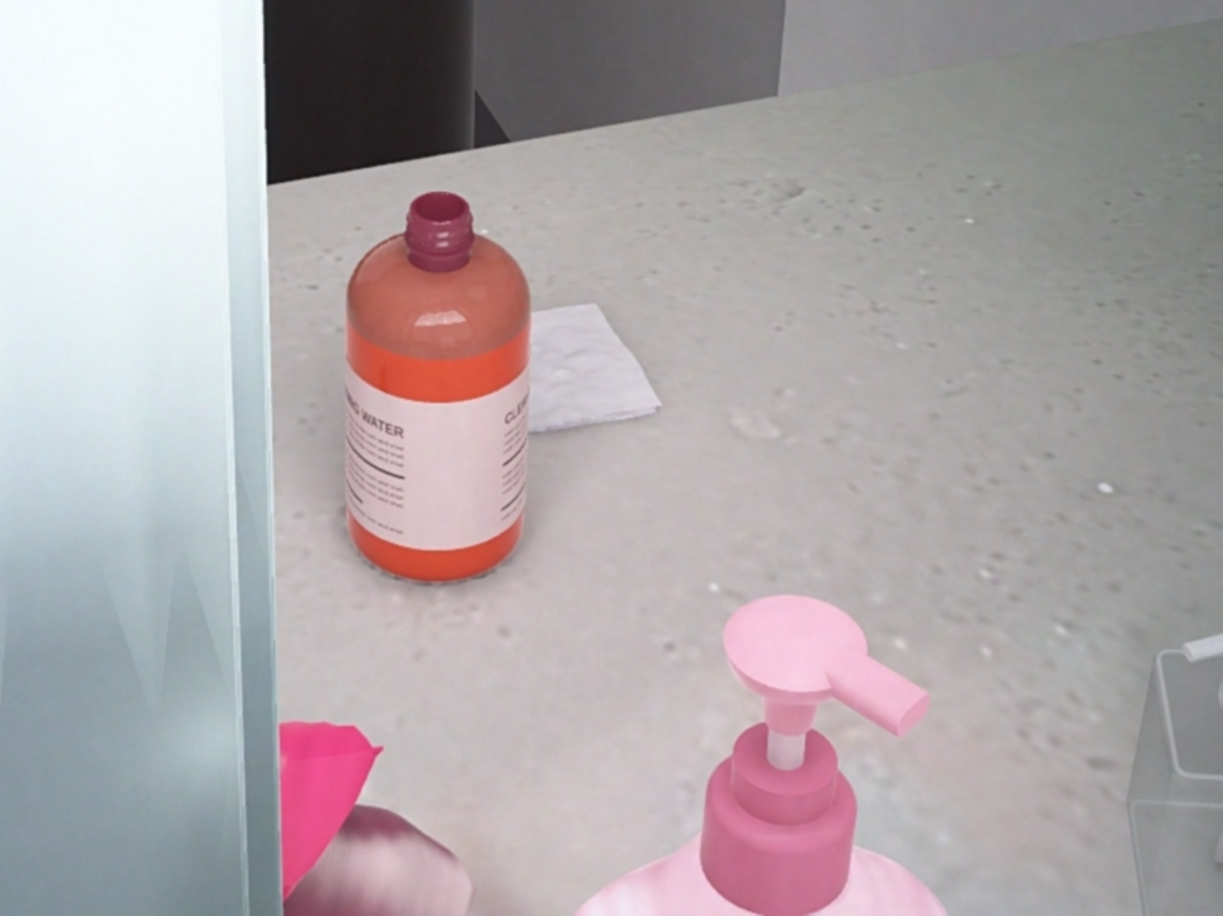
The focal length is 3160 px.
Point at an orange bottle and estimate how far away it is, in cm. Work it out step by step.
Location: (441, 494)
Endpoints: (438, 192), (438, 582)
Span in the image = 582 - 192 = 390 px
Actual span ~ 15.4 cm
Depth = focal length * actual span / span in the image = 3160 * 15.4 / 390 = 124.8 cm
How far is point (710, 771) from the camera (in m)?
1.14
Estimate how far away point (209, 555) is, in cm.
48.3
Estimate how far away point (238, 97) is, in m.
0.47
